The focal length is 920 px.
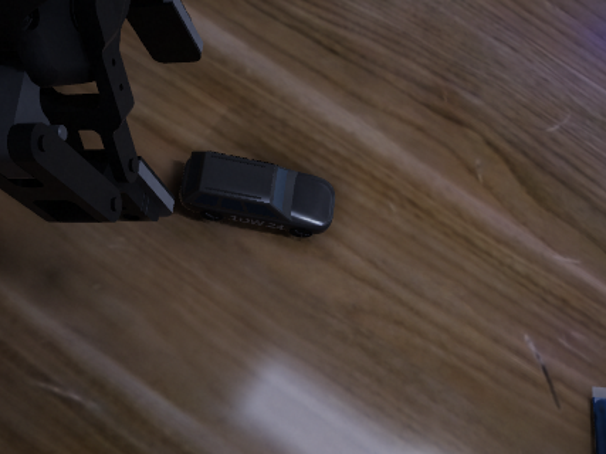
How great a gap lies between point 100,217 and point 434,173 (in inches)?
8.75

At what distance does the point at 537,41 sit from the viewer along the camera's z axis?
0.520 meters

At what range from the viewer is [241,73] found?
0.473 metres

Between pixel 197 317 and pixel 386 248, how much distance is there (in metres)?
0.100

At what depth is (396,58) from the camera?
496 mm

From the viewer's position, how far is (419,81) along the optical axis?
1.618 ft

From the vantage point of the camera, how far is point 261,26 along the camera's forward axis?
1.597 feet

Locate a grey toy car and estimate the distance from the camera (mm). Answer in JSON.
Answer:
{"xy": [295, 199], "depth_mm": 434}

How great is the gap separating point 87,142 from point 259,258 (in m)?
0.100

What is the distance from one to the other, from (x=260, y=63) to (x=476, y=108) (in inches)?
4.65

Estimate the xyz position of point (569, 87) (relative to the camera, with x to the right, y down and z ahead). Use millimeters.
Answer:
(148, -77, 512)

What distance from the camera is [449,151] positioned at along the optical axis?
0.480m

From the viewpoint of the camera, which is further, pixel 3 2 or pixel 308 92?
pixel 308 92

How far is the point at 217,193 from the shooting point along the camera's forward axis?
41.9 centimetres

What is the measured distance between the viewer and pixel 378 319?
0.436 metres

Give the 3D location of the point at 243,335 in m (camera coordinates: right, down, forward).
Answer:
(-0.027, 0.050, 0.420)

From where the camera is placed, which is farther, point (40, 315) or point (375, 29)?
point (375, 29)

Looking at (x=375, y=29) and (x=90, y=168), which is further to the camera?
(x=375, y=29)
